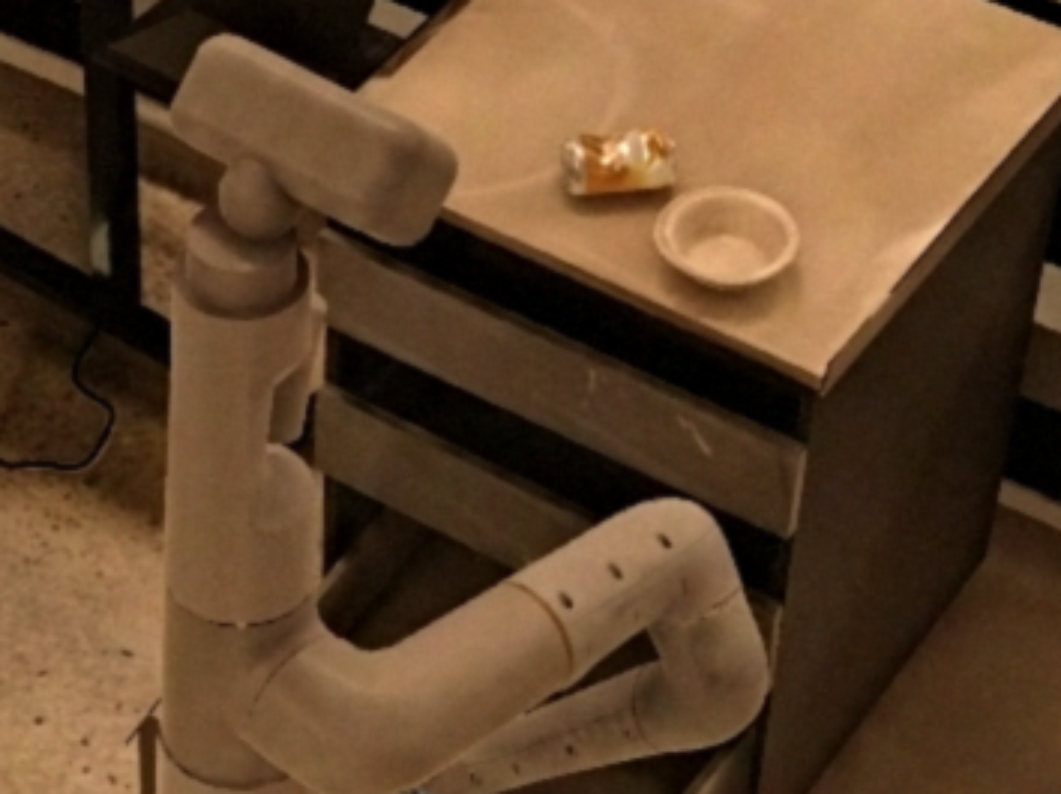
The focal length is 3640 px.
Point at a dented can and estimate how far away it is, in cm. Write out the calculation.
Pixel: (630, 157)
Endpoints: (561, 166), (673, 155)
Size in the image = sqrt((673 - 561)^2 + (166 - 155)^2) = 113 px
Actual size: about 11.7 cm
Distance from the camera = focal length * actual size / size in the image = 3640 * 11.7 / 113 = 376.9 cm
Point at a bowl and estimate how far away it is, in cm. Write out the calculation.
Pixel: (729, 250)
Endpoints: (653, 238), (800, 238)
Size in the image = 800 - 653 = 147 px
Actual size: about 14.6 cm
Distance from the camera = focal length * actual size / size in the image = 3640 * 14.6 / 147 = 361.5 cm
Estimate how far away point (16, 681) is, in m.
4.393
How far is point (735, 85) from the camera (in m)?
3.856
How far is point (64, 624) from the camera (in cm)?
446.0
